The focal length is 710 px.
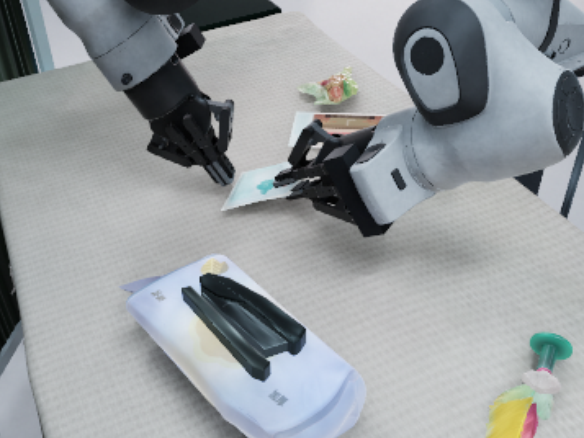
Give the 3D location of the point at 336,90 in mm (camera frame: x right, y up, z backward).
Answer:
(63, 187, -1039)

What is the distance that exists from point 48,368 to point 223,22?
1.41 m

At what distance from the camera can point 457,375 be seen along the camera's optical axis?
0.68 m

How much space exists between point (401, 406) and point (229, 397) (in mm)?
171

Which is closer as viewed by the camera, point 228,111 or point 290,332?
point 290,332

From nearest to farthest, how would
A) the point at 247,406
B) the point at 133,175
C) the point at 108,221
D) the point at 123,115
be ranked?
the point at 247,406
the point at 108,221
the point at 133,175
the point at 123,115

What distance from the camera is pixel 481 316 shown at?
2.405 feet

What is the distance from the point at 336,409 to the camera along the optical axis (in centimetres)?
56.5

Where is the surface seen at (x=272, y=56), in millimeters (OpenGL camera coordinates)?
(-34, 274, -1192)

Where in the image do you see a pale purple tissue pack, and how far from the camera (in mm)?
(285, 430), 545 mm

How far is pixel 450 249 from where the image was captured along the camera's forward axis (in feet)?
2.66

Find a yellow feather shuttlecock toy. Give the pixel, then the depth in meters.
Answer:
(504, 429), 0.622 meters

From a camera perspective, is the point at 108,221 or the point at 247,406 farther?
the point at 108,221

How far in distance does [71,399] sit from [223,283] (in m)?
0.19

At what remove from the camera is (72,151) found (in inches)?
38.62

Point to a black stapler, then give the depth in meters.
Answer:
(236, 312), 0.612 meters

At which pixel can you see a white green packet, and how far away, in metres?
(252,182), 0.873 metres

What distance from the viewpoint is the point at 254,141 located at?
99.1 cm

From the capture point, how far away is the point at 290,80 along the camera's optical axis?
1.12m

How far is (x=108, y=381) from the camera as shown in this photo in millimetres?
667

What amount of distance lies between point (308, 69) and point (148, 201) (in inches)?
15.89
